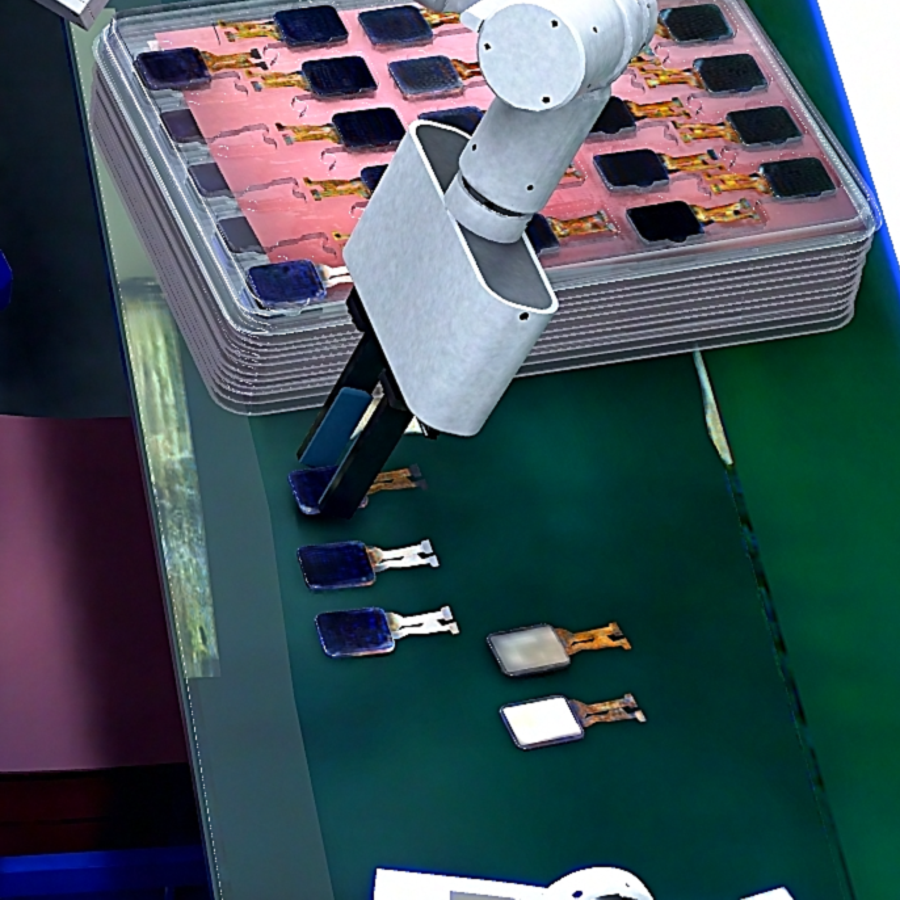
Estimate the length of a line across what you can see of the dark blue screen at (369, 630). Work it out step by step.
Real size: about 6.4 cm
Edges: (318, 636), (438, 623)
Size in pixels = sqrt((438 - 318)^2 + (636 - 623)^2) = 121 px
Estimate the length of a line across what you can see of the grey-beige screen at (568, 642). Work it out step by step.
Real size: about 7.2 cm
Edges: (494, 657), (621, 633)
Size in pixels = sqrt((621 - 494)^2 + (657 - 633)^2) = 129 px
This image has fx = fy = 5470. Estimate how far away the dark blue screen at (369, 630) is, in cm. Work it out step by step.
Distance from the camera = focal length * real size / size in pixels = 5470 * 6.4 / 121 = 289.3 cm
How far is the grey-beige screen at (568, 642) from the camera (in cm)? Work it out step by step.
Distance from the camera = focal length * real size / size in pixels = 5470 * 7.2 / 129 = 305.3 cm
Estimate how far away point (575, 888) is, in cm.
218.2
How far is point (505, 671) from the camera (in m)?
2.893
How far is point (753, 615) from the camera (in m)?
2.955
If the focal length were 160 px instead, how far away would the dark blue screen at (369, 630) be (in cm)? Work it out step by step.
Distance from the camera = focal length * real size / size in pixels = 160 * 6.4 / 121 = 8.5 cm
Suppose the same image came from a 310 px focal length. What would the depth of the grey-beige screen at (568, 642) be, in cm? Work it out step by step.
Distance from the camera = focal length * real size / size in pixels = 310 * 7.2 / 129 = 17.3 cm
